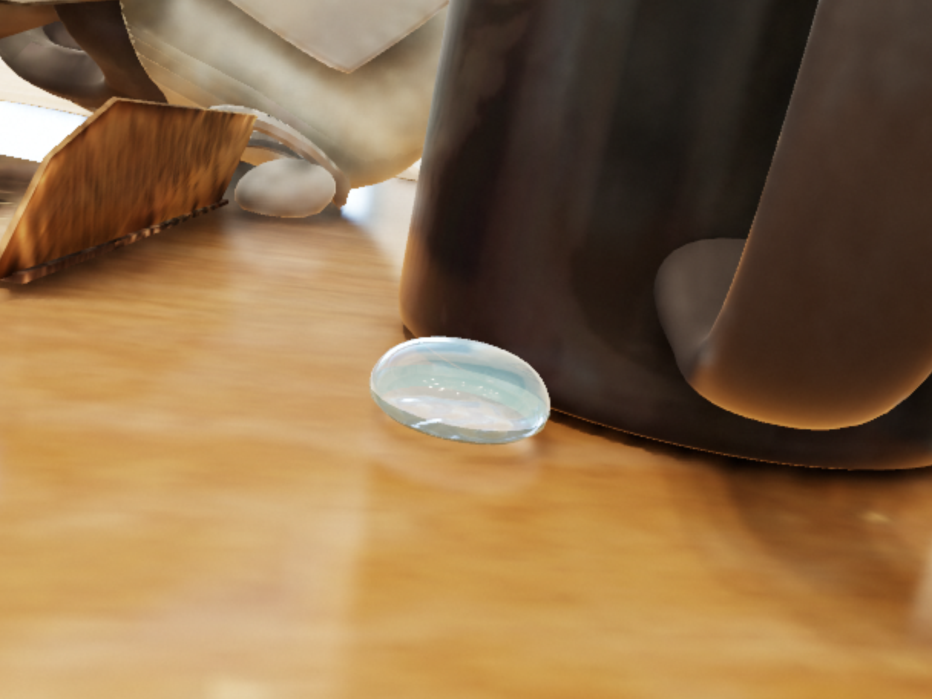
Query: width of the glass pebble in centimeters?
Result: 1.9
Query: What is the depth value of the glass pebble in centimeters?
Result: 9.4
